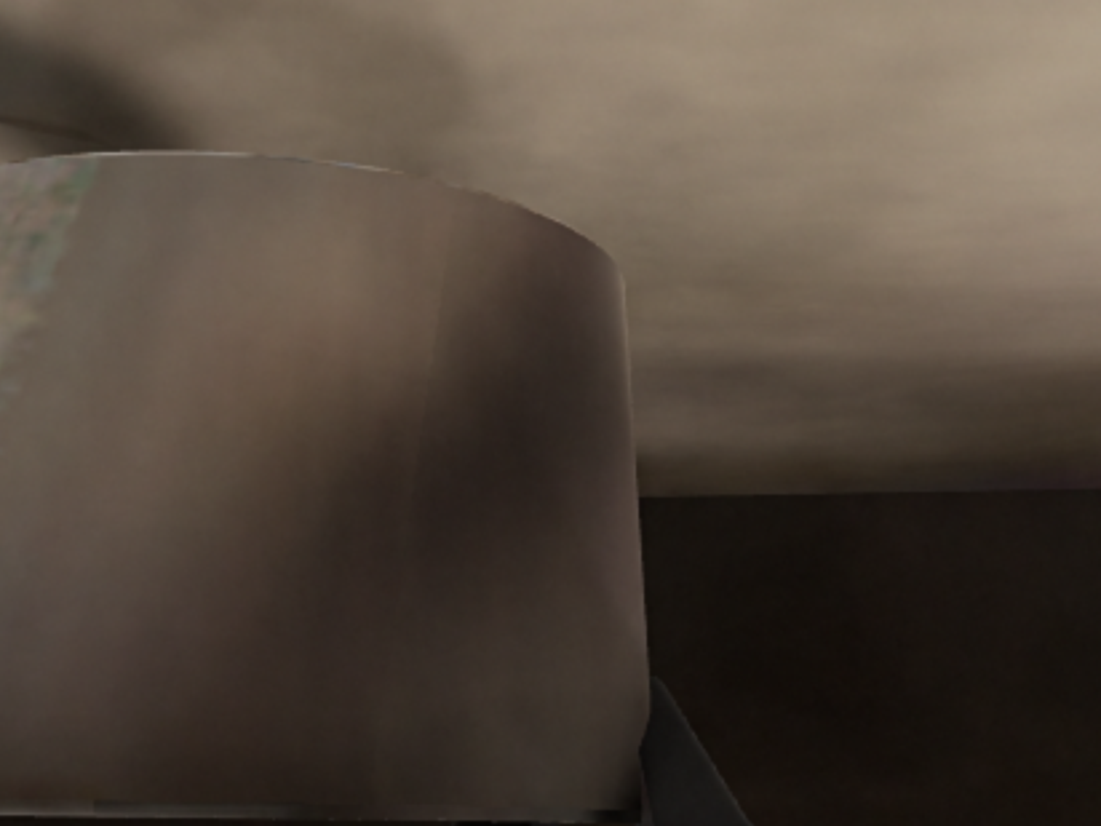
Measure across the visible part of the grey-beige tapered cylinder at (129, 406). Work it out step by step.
Actual size ≈ 4.8 cm
Endpoints: (125, 817), (133, 152)
Size in the image = √((133 - 125)² + (817 - 152)²) = 665 px
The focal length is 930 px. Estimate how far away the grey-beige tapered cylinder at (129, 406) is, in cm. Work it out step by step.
Distance = focal length · actual size / size in the image = 930 · 4.8 / 665 = 6.7 cm
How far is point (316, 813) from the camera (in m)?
0.061
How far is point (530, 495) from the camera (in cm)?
8.0
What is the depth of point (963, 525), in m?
0.621
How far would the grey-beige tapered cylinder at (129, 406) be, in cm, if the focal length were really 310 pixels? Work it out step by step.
Distance = focal length · actual size / size in the image = 310 · 4.8 / 665 = 2.2 cm
